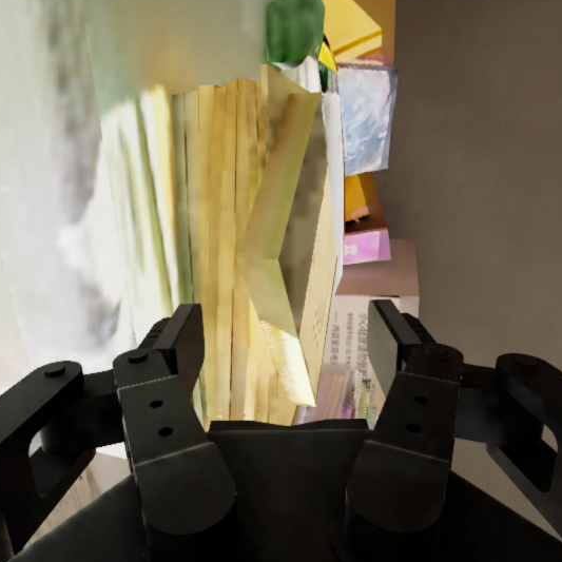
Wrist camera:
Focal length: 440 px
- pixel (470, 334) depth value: 156.4 cm.
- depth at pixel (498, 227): 141.6 cm.
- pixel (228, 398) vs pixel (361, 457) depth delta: 20.1 cm.
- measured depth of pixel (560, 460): 8.7 cm.
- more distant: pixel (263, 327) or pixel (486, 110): Pixel (486, 110).
